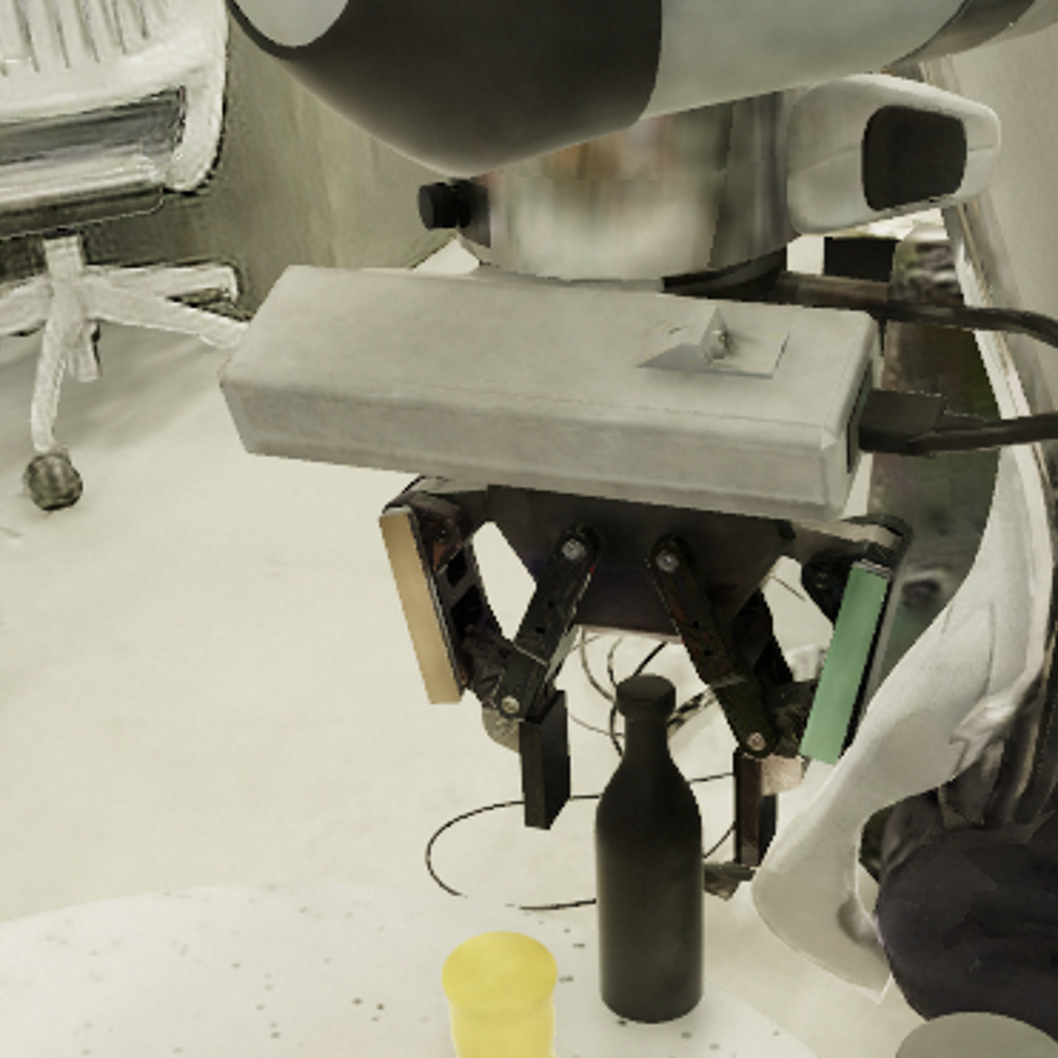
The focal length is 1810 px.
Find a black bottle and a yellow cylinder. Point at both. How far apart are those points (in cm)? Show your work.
Black bottle: pixel (660, 976), depth ≈ 53.5 cm
Yellow cylinder: pixel (517, 979), depth ≈ 49.4 cm
Difference in the image plane ≈ 4.2 cm
Depth difference = 53.5 − 49.4 = 4.1 cm
Distance = √(difference in the image plane² + depth difference²) = √(4.2² + 4.1²) = 5.9 cm
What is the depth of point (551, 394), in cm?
35.8
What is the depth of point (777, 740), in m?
0.481
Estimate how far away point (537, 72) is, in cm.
26.3
